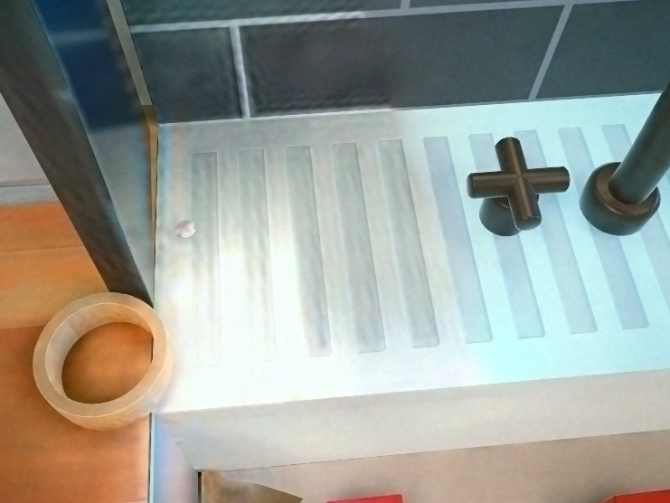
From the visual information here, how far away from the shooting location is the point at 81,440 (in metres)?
0.214

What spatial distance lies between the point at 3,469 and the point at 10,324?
0.157ft

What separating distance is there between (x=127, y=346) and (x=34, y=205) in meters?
0.069

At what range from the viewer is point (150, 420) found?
21.8cm

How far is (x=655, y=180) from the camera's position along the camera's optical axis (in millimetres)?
231

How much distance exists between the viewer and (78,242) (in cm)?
24.8

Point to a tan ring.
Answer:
[51,366]

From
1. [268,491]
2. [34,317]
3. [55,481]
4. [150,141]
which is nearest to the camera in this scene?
[55,481]

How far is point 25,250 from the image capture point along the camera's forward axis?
24.6cm

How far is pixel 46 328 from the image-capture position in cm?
21.5

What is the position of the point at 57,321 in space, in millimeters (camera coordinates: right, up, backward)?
(-87, -22, -216)

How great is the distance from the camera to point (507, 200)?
23.9 cm

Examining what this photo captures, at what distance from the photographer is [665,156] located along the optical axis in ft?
0.722

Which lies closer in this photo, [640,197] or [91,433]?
[91,433]

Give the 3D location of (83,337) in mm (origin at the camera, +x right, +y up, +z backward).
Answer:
(-84, -29, -230)

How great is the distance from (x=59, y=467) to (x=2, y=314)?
2.28 inches

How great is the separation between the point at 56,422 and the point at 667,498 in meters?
0.227

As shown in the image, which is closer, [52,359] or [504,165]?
[52,359]
